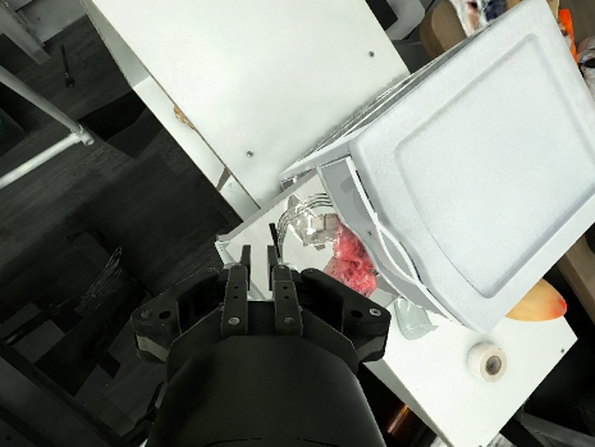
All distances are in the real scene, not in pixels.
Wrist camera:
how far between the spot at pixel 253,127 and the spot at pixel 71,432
roughly 47.9 cm
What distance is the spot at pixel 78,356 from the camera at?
It's 44.2 cm away.
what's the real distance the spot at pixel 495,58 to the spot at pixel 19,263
They're about 141.1 cm apart.
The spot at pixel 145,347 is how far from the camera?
About 11.5 cm.
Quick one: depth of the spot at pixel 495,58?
Looks like 21.0 cm.
